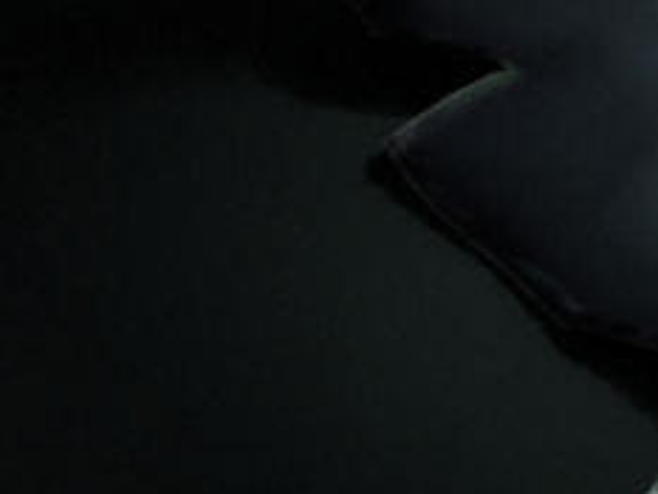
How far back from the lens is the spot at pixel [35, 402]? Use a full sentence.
The distance from the camera to the spot at pixel [35, 402] comes out to 585 millimetres.
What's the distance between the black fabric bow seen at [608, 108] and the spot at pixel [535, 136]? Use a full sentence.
The spot at pixel [535, 136] lies at a distance from the black fabric bow seen at [608, 108] of about 12 millimetres.
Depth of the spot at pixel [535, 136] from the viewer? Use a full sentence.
Along the camera's viewing axis, the spot at pixel [535, 136] is 619 millimetres out.
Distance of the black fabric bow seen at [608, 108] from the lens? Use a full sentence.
The estimated depth of the black fabric bow seen at [608, 108] from the camera is 622 millimetres.
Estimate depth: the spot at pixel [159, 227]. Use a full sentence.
The spot at pixel [159, 227] lies at roughly 619 millimetres from the camera.
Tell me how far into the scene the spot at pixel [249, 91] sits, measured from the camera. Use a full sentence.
In this image, the depth of the spot at pixel [249, 91] is roughly 650 millimetres.
